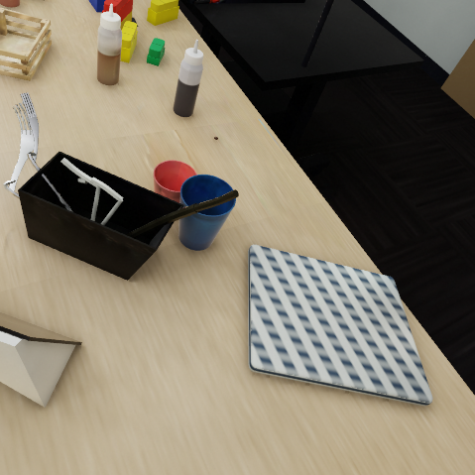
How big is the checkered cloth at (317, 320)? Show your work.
Real size ≈ 29.5 cm
Opposite edges: (247, 307), (414, 340)
Size in pixels = √((414 - 247)² + (340 - 307)²) = 170 px
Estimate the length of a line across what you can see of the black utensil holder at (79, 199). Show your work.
Real size ≈ 14.8 cm
Opposite edges: (38, 241), (93, 165)
Size in pixels = √((93 - 38)² + (241 - 165)²) = 94 px
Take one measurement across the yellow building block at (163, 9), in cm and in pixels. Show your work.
Real size ≈ 9.8 cm
Opposite edges: (147, 14), (179, 5)
Size in pixels = √((179 - 147)² + (14 - 5)²) = 33 px
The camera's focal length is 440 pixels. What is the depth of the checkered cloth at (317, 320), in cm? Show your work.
Depth = focal length × real size / size in pixels = 440 × 29.5 / 170 = 76.4 cm
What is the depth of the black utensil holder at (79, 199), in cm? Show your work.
Depth = focal length × real size / size in pixels = 440 × 14.8 / 94 = 69.3 cm
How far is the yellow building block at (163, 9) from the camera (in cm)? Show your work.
Depth = focal length × real size / size in pixels = 440 × 9.8 / 33 = 130.7 cm
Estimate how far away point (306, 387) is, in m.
0.667
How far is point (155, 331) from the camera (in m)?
0.655
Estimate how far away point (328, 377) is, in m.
0.664
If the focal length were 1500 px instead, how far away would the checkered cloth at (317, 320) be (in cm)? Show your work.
Depth = focal length × real size / size in pixels = 1500 × 29.5 / 170 = 260.3 cm
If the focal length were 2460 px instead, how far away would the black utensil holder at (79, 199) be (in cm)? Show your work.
Depth = focal length × real size / size in pixels = 2460 × 14.8 / 94 = 387.3 cm
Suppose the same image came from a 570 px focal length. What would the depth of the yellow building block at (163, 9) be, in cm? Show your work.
Depth = focal length × real size / size in pixels = 570 × 9.8 / 33 = 169.3 cm
